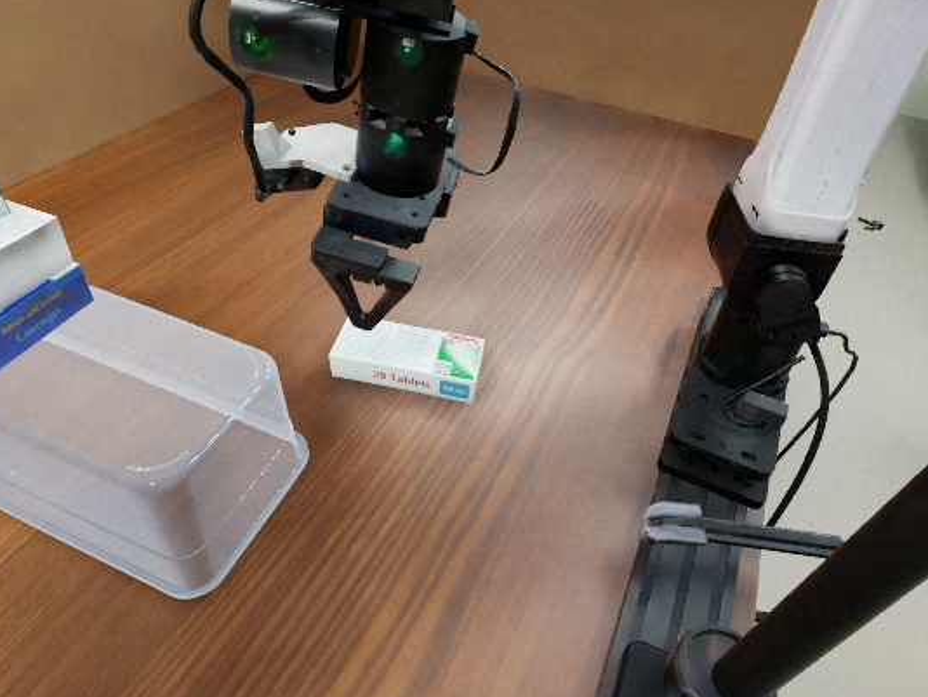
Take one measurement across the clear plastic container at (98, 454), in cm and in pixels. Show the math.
Physical span ≈ 15.9 cm
Edges: (38, 529), (150, 307)
Span in the image = √((150 - 38)² + (529 - 307)²) = 249 px
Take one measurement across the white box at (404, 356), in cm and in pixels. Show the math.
Physical span ≈ 12.0 cm
Edges: (335, 343), (479, 371)
Span in the image = √((479 - 335)² + (371 - 343)²) = 147 px
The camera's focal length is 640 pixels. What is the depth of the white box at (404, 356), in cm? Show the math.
Depth = focal length · physical span / span in the image = 640 · 12.0 / 147 = 52.2 cm
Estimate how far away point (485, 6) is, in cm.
100.2
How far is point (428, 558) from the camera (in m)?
0.417
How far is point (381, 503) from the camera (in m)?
0.446
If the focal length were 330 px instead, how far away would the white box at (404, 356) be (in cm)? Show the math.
Depth = focal length · physical span / span in the image = 330 · 12.0 / 147 = 26.9 cm
